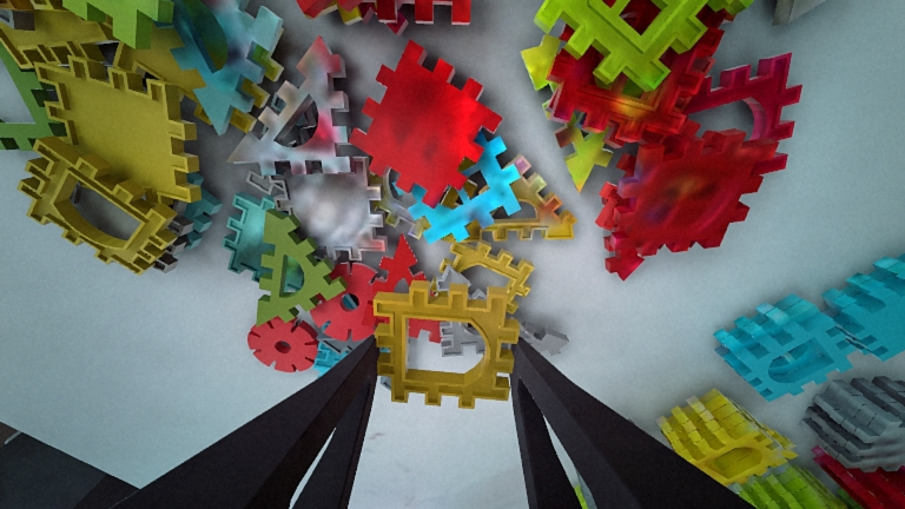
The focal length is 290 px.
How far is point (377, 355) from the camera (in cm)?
11.0
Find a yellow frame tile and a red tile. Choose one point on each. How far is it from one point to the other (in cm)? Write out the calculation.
Yellow frame tile: at (476, 310), depth ~ 9.9 cm
Red tile: at (418, 126), depth ~ 11.9 cm
Gap across the image ~ 7.4 cm
Depth gap = 11.9 - 9.9 = 2.0 cm
Straight-line distance = sqrt(gap across the image**2 + depth gap**2) = sqrt(7.4**2 + 2.0**2) = 7.7 cm
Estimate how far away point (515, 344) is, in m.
0.10
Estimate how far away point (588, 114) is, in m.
0.11
